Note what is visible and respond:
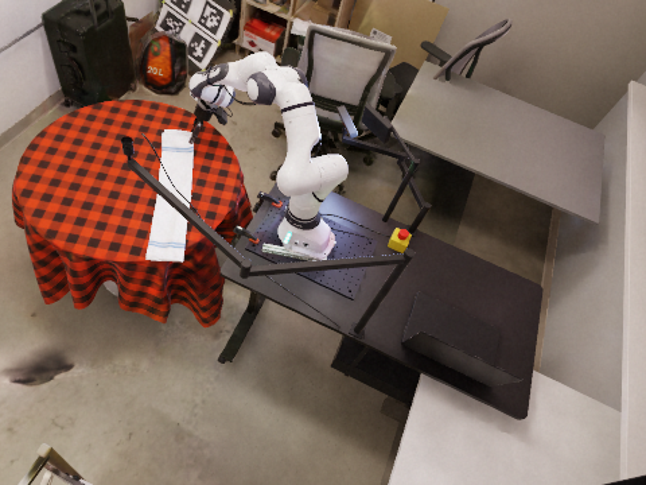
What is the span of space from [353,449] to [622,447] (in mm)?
1108

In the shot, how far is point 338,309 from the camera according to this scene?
1801mm

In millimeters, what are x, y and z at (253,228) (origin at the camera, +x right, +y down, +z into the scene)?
(-279, -57, 1920)

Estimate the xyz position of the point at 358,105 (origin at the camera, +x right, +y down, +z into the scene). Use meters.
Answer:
(0.194, -0.758, 2.705)

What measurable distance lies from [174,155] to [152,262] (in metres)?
0.549

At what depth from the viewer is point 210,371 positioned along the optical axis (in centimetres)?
235.3

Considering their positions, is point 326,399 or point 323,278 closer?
point 323,278

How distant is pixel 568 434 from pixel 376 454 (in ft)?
2.857

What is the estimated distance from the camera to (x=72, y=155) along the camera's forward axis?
1.990 metres

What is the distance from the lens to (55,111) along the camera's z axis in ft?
10.083

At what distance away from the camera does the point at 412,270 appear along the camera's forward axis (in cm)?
198.2

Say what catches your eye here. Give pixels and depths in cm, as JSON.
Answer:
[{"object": "laptop computer", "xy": [452, 342], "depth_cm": 181.1}]

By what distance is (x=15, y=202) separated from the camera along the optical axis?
1969 mm

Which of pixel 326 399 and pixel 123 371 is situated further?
pixel 326 399

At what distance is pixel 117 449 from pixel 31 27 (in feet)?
7.626

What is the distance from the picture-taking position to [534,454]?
1.729m

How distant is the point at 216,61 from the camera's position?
371.6 cm

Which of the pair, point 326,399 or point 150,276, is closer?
point 150,276
